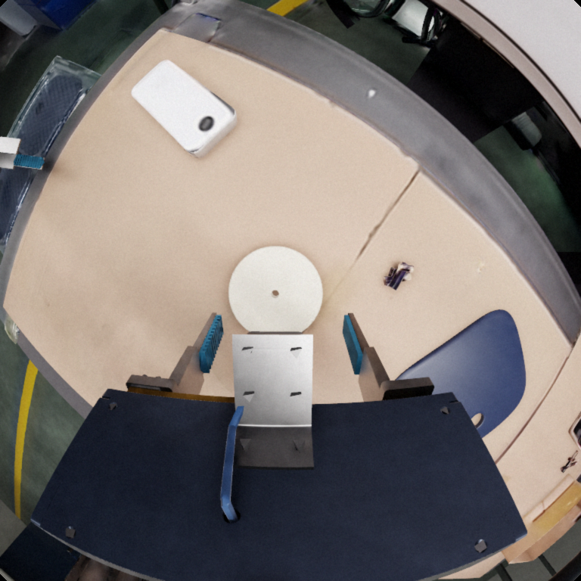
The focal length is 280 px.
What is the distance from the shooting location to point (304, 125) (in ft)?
0.962

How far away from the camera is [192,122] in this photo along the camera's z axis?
0.267 meters

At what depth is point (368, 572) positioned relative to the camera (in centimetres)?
4.4

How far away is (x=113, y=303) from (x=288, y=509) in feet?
1.136

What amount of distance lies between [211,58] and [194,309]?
13.47 inches

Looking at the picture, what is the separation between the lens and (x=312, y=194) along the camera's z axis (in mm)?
303

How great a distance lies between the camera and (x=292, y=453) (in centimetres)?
8.2

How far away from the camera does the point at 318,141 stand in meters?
0.296

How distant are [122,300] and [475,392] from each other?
1.632 feet

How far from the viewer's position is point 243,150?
297mm

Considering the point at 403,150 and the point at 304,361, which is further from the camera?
the point at 403,150

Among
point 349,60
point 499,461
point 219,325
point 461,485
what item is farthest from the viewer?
point 499,461

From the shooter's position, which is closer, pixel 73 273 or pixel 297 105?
pixel 297 105

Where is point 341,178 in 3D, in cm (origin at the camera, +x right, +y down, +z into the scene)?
(5.9, -12.8, 30.1)

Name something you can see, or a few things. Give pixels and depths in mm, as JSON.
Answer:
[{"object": "white disc", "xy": [293, 282], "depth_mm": 298}, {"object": "small black cylinders", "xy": [393, 278], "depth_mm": 304}, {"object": "white power bank", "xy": [190, 98], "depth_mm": 263}]

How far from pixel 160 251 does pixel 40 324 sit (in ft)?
0.876

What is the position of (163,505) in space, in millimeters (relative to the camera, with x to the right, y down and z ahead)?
(-39, 65, 61)

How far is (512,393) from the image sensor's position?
32.5 centimetres
